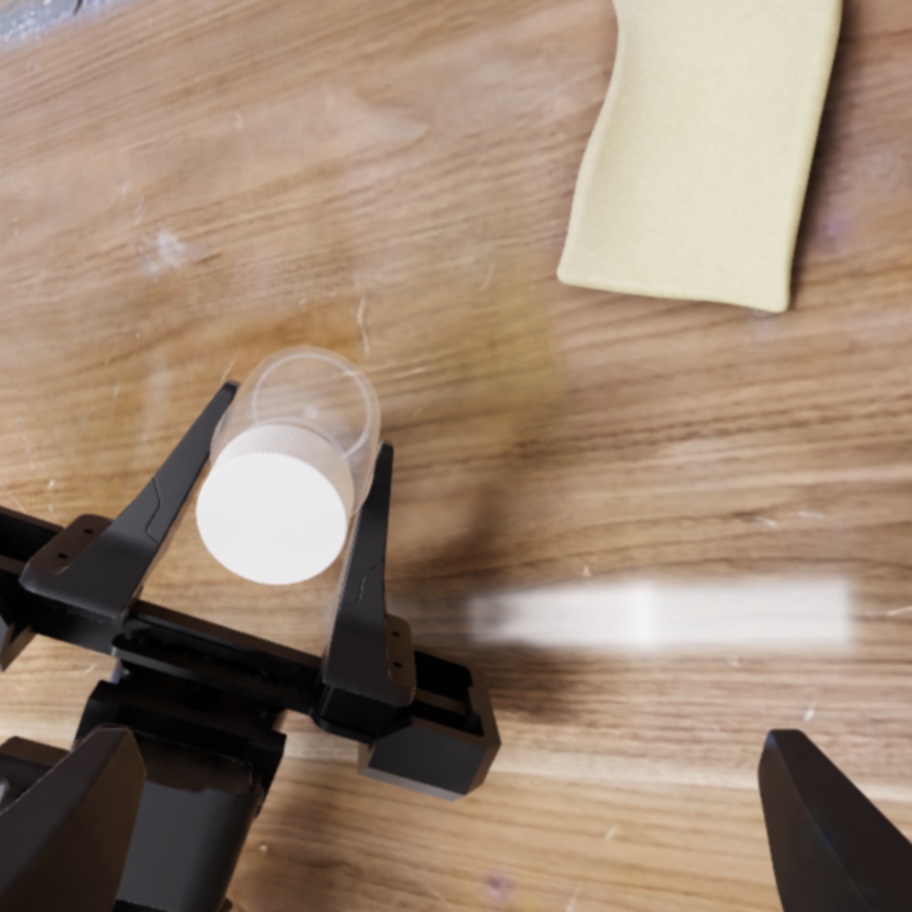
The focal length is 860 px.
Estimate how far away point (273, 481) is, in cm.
20.9
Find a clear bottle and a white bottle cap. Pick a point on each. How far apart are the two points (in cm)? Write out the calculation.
Clear bottle: at (291, 380), depth ≈ 24.0 cm
White bottle cap: at (281, 482), depth ≈ 20.9 cm
Offset in the image plane ≈ 3.1 cm
Depth offset = 24.0 − 20.9 = 3.1 cm
Total distance = √(offset in the image plane² + depth offset²) = √(3.1² + 3.1²) = 4.4 cm
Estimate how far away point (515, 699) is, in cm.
34.3
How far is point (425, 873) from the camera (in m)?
0.366
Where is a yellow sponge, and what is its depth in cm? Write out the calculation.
Location: (739, 101)
Edges: (595, 122), (812, 162)
Span in pixels = √((812 − 595)² + (162 − 122)²) = 221 px
Actual span ≈ 7.3 cm
Distance from the camera = focal length × actual span ÷ span in pixels = 860 × 7.3 ÷ 221 = 28.4 cm
